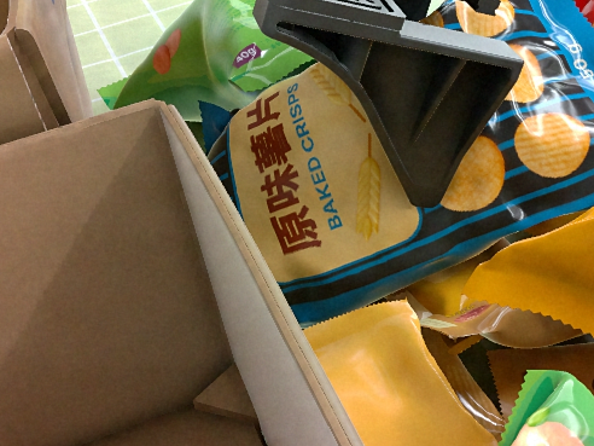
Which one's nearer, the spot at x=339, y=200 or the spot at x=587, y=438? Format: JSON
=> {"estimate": "spot at x=587, y=438"}
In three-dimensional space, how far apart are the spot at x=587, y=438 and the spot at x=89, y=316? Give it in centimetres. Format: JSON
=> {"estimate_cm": 19.2}
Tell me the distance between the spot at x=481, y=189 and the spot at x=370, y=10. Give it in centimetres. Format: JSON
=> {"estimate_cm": 10.8}
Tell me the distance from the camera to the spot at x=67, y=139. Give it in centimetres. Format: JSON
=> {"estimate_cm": 35.1}
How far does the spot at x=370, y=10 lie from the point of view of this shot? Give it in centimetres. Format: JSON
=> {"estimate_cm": 35.8}
